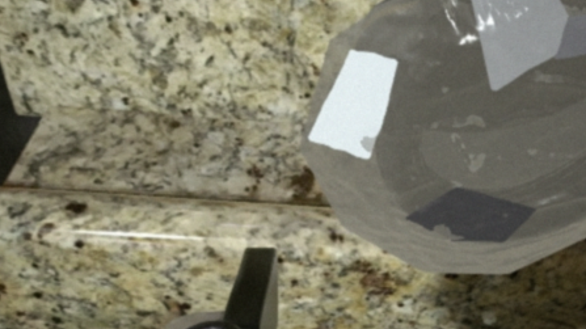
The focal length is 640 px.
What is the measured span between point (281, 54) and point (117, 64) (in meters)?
0.103

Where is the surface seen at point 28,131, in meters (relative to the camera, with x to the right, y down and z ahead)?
(-0.637, -0.081, 1.613)

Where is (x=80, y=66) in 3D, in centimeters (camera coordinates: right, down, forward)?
(-13.2, -6.2, 41.3)

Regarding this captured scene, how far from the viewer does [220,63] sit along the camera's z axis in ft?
1.326

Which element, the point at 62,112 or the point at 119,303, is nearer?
the point at 119,303

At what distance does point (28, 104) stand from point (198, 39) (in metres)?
0.129

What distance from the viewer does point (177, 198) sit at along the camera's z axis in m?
0.369

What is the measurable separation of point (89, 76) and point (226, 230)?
0.148m

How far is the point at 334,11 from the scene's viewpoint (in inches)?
14.66

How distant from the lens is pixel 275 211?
35.8cm

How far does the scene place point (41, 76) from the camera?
1.382 feet

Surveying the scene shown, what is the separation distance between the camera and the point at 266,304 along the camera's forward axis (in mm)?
132

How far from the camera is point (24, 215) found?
352 millimetres

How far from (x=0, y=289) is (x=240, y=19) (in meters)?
0.205

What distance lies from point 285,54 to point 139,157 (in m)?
0.110

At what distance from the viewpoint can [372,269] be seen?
0.350m

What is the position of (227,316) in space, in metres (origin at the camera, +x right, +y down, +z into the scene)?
(-0.012, 0.028, 0.123)

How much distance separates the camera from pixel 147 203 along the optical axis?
36.0 centimetres

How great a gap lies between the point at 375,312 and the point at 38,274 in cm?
19.0
